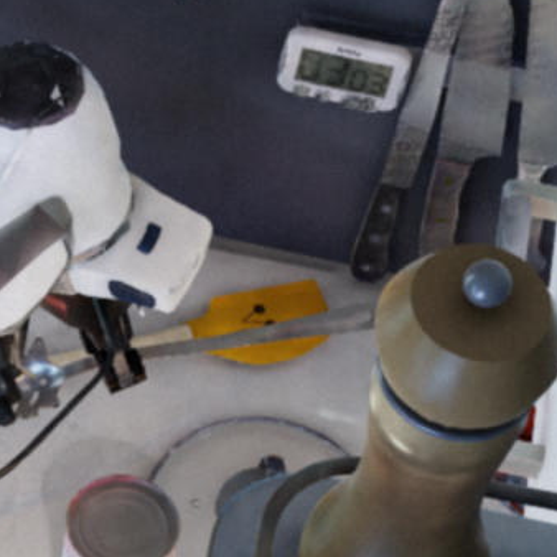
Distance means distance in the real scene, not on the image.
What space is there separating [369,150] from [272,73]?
10.0cm

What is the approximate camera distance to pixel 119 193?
162.2 cm

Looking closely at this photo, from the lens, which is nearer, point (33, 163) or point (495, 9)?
point (33, 163)

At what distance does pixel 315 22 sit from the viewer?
1786mm

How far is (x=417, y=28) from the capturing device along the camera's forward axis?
1790 mm

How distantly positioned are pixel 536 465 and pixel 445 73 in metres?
0.564

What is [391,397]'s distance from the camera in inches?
31.18

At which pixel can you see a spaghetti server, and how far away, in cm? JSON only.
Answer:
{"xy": [332, 322], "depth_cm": 190.4}

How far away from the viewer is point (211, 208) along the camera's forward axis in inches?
78.17

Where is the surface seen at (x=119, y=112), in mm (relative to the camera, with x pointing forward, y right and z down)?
(1913, -115, -119)

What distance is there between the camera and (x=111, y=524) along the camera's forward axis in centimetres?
173.2

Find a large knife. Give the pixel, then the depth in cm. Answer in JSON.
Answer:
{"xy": [490, 15], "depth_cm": 174.0}

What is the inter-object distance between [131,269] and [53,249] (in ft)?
0.296

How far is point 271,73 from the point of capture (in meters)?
1.851

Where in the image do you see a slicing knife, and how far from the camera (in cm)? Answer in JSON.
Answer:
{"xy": [411, 149], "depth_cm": 186.2}

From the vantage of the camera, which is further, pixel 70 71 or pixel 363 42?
pixel 363 42

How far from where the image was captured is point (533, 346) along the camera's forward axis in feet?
2.508

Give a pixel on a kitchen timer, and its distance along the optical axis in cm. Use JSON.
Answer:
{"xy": [350, 66], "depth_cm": 177.6}

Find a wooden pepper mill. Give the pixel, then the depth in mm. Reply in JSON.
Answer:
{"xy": [407, 493], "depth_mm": 825}

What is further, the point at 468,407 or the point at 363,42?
the point at 363,42

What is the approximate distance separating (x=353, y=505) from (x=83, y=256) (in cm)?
78.3

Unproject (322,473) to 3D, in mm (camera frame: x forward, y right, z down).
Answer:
(923, 15, 68)
